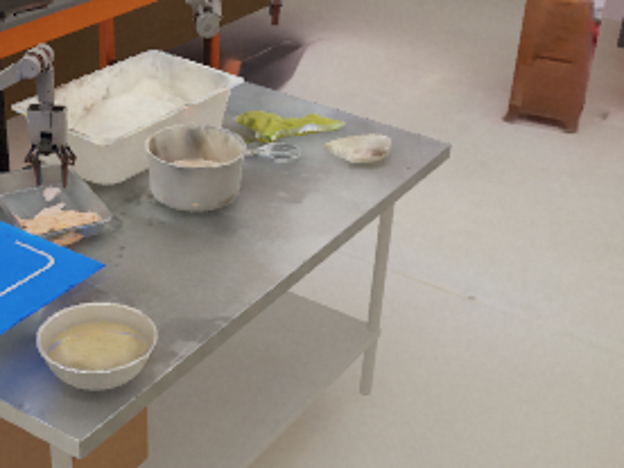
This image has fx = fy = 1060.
**Which object lies further away from the lens, the metal bowl at pixel [116, 342] or the green cloth at pixel [279, 127]?**
The green cloth is deeper.

**What's the camera's distance to the grey metal tray at pixel [5, 186]? Report lengths in m.**
I'd estimate 2.49 meters.

**Compared to the spot at pixel [46, 347], how much farther from the lens is the grey metal pot at pixel [209, 188]? Report lengths in m.**
The grey metal pot at pixel [209, 188] sits 0.52 meters further back.

**does the spot at pixel [279, 123] sit further than 1.4 meters away from the lens**
yes

**How far away does the spot at pixel [256, 288] sit from the point where this was shot? Report lengths in m.**
2.23 meters.

